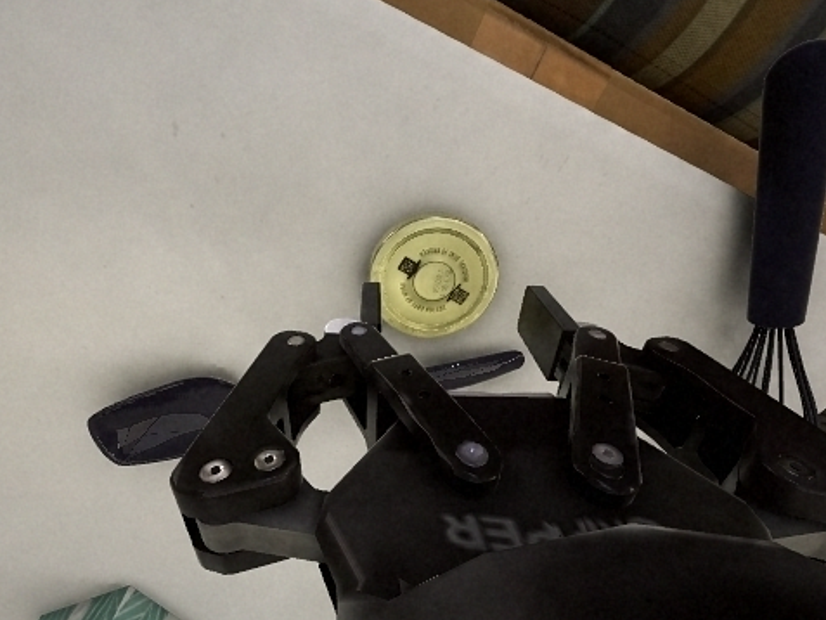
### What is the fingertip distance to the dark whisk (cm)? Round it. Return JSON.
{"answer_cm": 16}

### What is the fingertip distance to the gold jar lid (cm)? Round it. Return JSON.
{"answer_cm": 3}

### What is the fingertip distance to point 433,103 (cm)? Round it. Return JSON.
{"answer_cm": 9}

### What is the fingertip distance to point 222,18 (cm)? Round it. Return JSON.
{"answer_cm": 14}

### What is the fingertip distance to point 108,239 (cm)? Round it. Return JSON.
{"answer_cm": 17}

